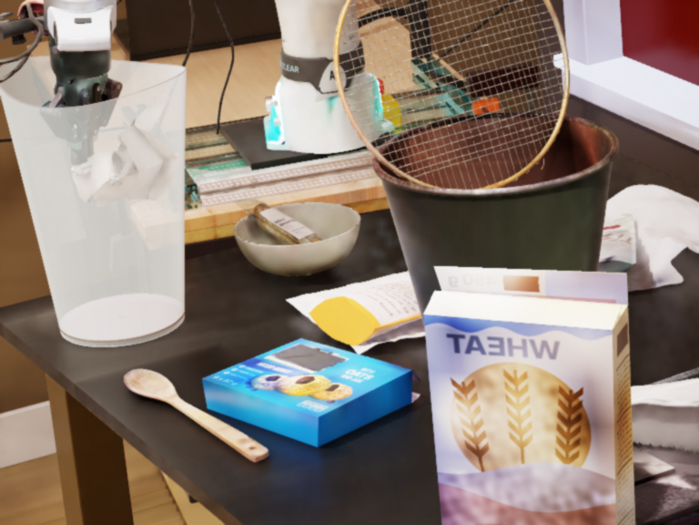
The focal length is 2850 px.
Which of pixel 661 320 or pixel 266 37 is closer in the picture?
pixel 661 320

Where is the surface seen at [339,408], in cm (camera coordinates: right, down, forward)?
(-1.2, 16.2, 315.6)

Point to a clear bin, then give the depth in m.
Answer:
[88, 233], 3.435 m

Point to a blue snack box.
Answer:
(269, 382)

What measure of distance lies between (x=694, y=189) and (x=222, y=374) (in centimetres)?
86.8

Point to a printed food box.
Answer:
[558, 398]

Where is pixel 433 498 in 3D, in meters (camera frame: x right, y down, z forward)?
(0.089, 0.248, 3.002)

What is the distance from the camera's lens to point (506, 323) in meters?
2.684

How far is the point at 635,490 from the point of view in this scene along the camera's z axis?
2915 mm

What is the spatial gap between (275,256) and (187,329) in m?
0.164

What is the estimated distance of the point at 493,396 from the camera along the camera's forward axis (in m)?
2.723

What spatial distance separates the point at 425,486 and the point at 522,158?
48.6 cm

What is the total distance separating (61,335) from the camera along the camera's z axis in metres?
3.548

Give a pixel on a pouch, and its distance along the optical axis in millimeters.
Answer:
[359,312], 3390 millimeters

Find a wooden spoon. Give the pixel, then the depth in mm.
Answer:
(150, 382), 3360 mm

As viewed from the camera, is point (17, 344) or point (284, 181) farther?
point (284, 181)

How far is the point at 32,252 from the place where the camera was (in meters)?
5.001

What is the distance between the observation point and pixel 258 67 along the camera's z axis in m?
4.628

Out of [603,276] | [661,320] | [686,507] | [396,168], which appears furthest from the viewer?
[661,320]

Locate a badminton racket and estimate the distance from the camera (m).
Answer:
(382, 160), 3.196 m

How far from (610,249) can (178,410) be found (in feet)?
1.946

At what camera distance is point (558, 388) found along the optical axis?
8.834ft

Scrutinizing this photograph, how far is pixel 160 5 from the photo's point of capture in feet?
15.349
